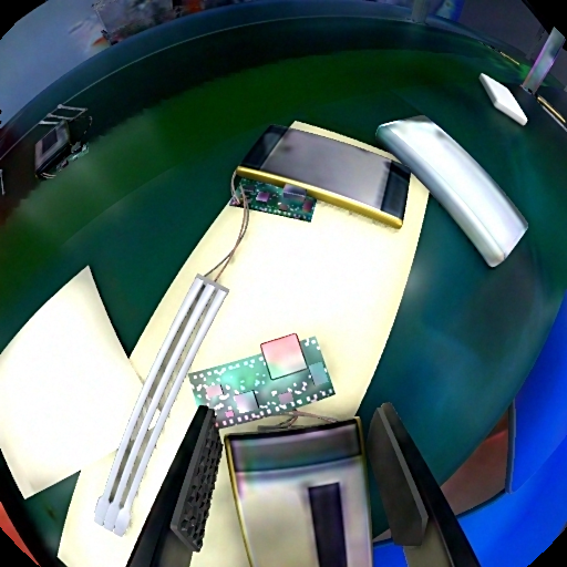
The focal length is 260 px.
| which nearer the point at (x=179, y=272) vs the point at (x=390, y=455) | the point at (x=390, y=455) |
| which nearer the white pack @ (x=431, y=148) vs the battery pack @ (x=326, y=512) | the battery pack |
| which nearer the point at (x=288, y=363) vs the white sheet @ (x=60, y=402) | the point at (x=288, y=363) |
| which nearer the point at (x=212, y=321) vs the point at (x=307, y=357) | the point at (x=307, y=357) |
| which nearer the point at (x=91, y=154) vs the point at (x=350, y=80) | the point at (x=91, y=154) |
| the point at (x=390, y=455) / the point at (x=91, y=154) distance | 321 mm |
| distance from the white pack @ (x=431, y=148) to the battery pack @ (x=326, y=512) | 237 mm |
